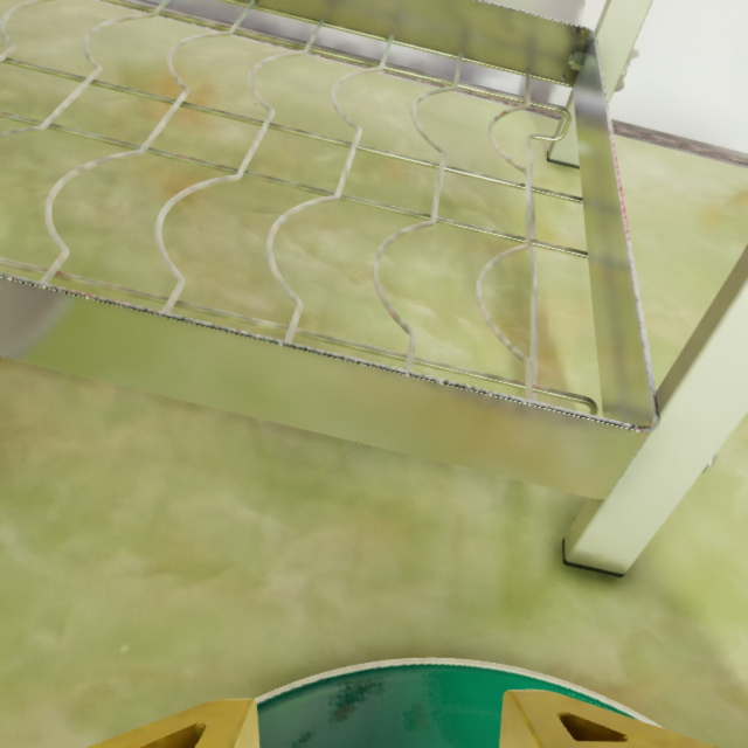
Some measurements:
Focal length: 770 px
Q: Would the silver dish rack located at (215, 362) remain out ahead of the end effector after it moves 6 centimetres forward? Reply YES or NO.
A: YES
Q: is the silver dish rack located at (215, 362) more right than the gripper fingers
Reply YES or NO.
A: NO
Q: fingertips to the spot at pixel (742, 645), forward component along the gripper's axis only? No need to be exact.
A: approximately 12 centimetres
Q: Hey, is the hand aimed at the spot at pixel (208, 544) to within about 3.2 centimetres? Reply YES or NO.
A: NO
Q: Is the gripper lined up with the spot at pixel (457, 224) to within 3 centimetres? Reply YES or NO.
A: NO
Q: Determine the left-right offset of the spot at pixel (742, 645) from the fingertips. No need to be exact.
A: 12 centimetres to the right
